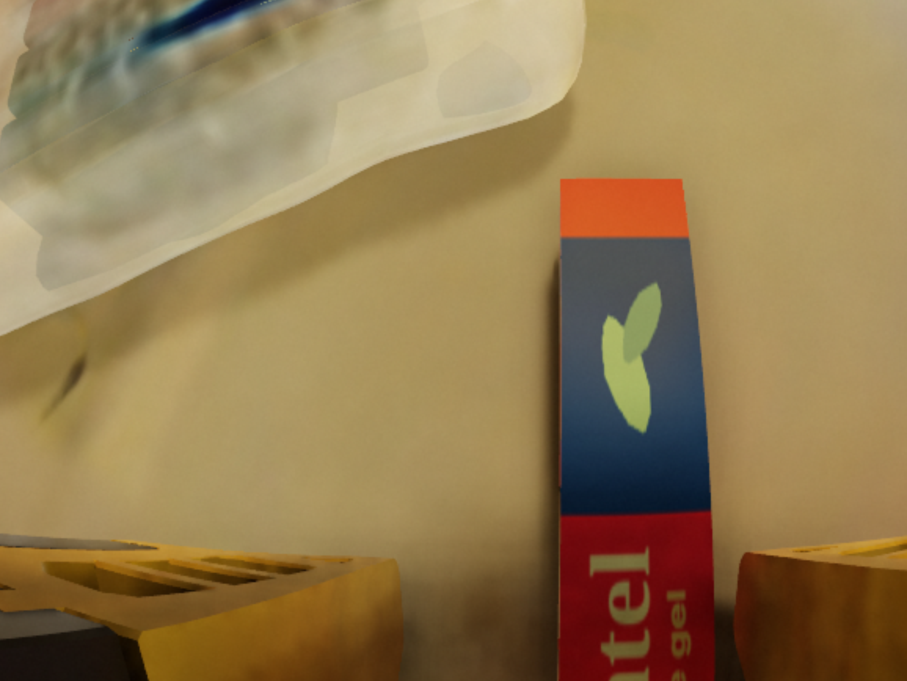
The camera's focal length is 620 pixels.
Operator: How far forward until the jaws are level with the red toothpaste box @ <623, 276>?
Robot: about 1.2 cm
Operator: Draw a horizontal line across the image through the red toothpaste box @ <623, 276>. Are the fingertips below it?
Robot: yes
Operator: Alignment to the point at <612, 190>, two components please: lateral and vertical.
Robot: right: 0.7 cm / up: 5.7 cm
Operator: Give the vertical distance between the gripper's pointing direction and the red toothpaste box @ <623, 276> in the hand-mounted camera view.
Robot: up: 4.3 cm
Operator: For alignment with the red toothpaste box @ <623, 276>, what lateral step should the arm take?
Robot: right: 0.8 cm
